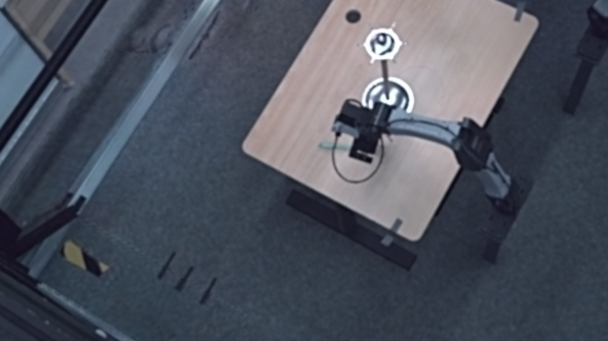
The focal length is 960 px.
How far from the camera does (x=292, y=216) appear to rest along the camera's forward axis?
3437 mm

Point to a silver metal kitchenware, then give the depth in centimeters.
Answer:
[387,44], 251.7 centimeters

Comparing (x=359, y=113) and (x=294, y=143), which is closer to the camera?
(x=359, y=113)

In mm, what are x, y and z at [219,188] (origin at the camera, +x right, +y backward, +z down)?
(-308, -3498, 65)

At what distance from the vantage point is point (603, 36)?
2.853 metres

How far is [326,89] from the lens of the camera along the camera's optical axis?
9.589 ft

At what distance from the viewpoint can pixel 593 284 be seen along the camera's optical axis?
3263 millimetres

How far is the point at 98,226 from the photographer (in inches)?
137.70

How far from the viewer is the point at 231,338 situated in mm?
3323

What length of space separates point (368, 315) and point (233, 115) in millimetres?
892

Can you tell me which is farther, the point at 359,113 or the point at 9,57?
the point at 9,57

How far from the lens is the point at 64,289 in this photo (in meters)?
3.435

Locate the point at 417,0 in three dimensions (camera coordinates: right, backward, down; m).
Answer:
(0.353, -2.986, -0.529)

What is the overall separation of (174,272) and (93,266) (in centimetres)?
29.7

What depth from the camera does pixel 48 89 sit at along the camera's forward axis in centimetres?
360.2

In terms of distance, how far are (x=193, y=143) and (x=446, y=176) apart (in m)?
1.129

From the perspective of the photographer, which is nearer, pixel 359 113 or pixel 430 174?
pixel 359 113

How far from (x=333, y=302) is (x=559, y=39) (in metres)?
1.276
